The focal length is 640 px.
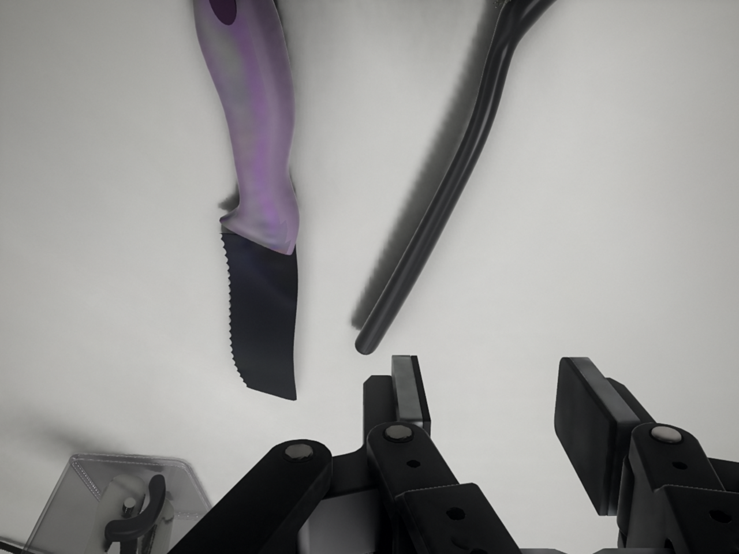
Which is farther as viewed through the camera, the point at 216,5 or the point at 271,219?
the point at 271,219

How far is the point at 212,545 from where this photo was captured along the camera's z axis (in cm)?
9.0

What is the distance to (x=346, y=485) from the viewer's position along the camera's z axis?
0.374 feet

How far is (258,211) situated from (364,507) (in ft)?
0.58

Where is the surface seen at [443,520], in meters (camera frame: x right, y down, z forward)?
(0.010, 0.034, 0.089)

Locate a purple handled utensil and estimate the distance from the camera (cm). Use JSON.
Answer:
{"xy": [260, 106], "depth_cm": 23.2}

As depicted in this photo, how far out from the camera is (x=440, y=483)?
0.10 metres

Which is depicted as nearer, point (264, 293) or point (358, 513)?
point (358, 513)

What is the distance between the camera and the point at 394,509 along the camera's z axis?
0.332 ft

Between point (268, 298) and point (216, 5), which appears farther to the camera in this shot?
point (268, 298)

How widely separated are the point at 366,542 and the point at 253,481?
2.7 centimetres

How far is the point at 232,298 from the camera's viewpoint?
1.098ft

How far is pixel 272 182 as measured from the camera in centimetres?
25.8

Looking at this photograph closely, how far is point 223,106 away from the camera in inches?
9.33

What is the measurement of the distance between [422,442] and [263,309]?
22.9cm

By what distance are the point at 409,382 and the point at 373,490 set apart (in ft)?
0.12

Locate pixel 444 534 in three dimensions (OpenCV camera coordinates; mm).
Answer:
(10, 34, 86)

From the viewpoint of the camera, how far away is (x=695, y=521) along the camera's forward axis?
0.09m
